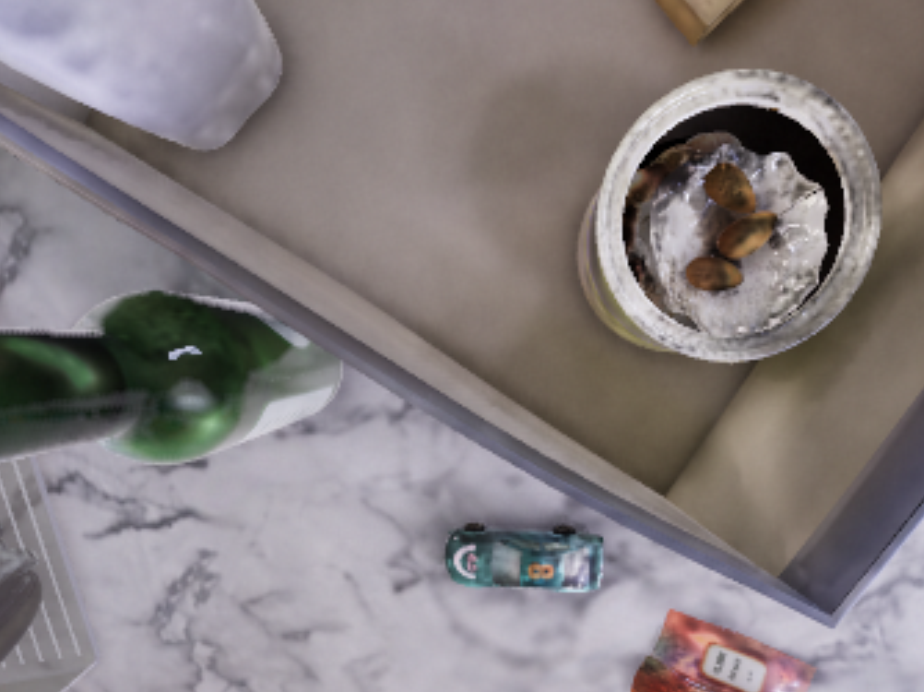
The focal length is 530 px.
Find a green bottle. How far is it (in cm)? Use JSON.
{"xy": [219, 388], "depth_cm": 14.0}
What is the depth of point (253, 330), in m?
0.160
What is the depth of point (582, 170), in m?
0.221
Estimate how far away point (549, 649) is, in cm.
25.4
